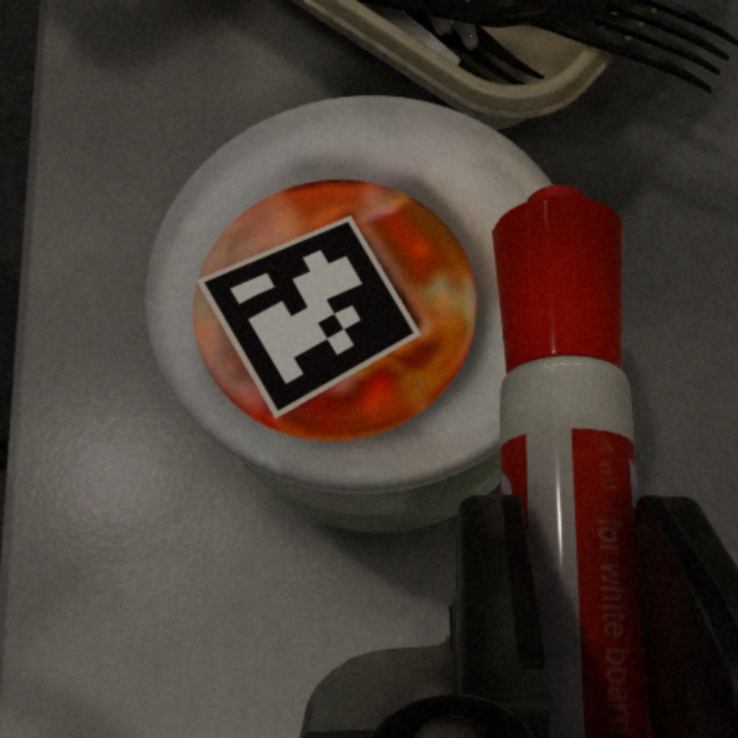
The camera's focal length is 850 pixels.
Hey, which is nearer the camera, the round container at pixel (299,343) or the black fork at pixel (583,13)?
The round container.
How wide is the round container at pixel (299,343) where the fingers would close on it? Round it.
~6cm.
